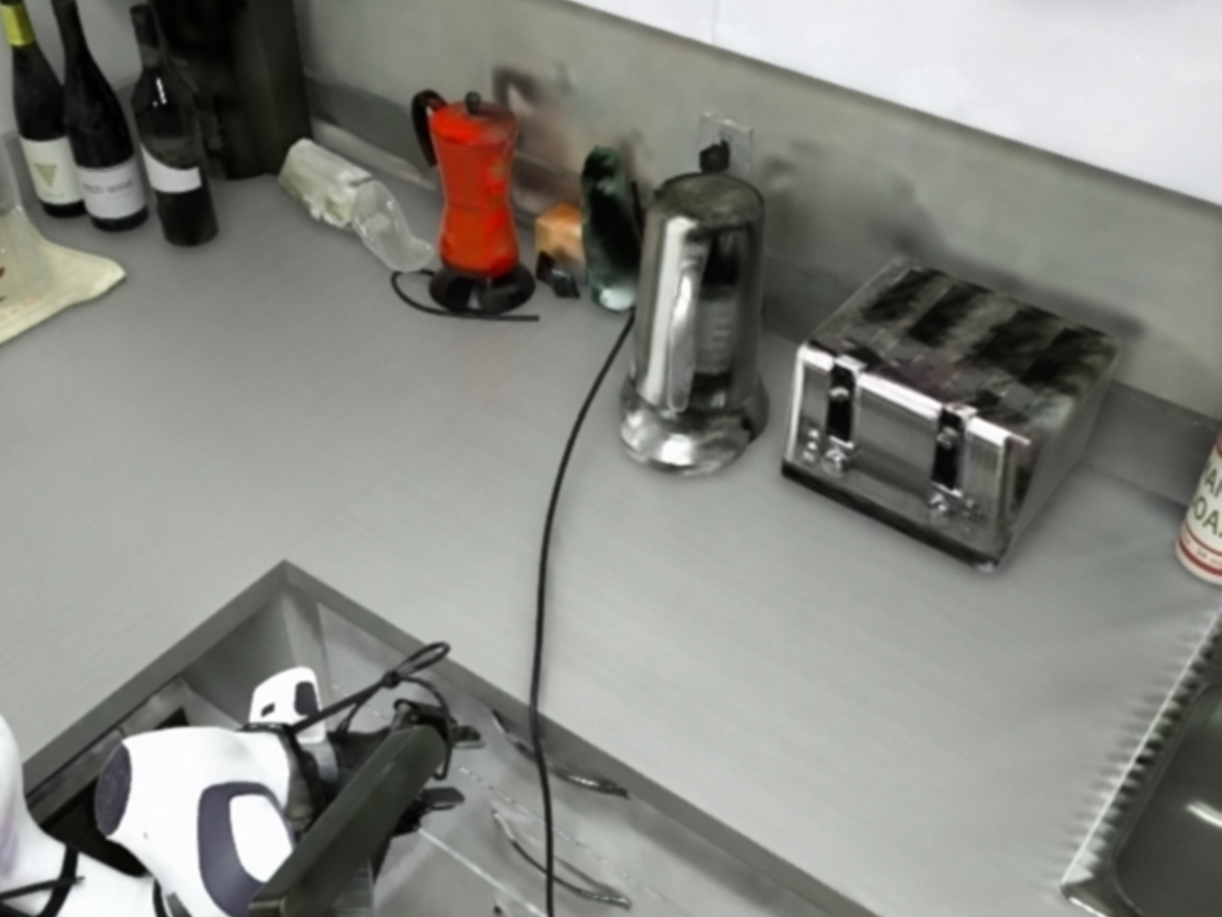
Give the true size of the steel kettle at column 685, row 272 along its longest axis. Answer in meters.
Answer: Approximately 0.25 meters
Which is closer to where the photo was taken from, the steel kettle at column 685, row 272 or the cream printed cloth?
Answer: The steel kettle
width check, the steel toaster vs 0.6 meters: is it wider
Return a boolean.
Answer: False
For a two-finger grasp, how wide is the steel kettle at column 685, row 272 in meters?
Answer: Approximately 0.13 meters
